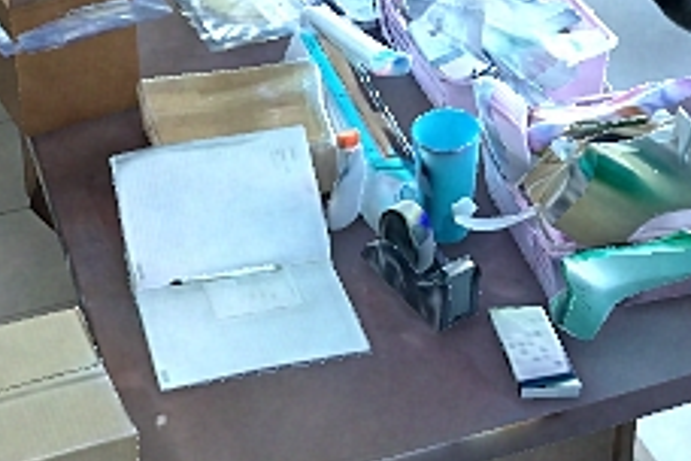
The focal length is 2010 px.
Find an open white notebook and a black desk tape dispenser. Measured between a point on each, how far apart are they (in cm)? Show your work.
Open white notebook: pixel (225, 189), depth ≈ 244.4 cm
Black desk tape dispenser: pixel (434, 286), depth ≈ 228.8 cm
Offset across the image ≈ 25.9 cm
Depth offset = 244.4 - 228.8 = 15.6 cm
Distance = √(offset across the image² + depth offset²) = √(25.9² + 15.6²) = 30.2 cm
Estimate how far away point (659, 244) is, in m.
2.22
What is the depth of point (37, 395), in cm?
206.8
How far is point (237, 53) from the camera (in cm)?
283.1
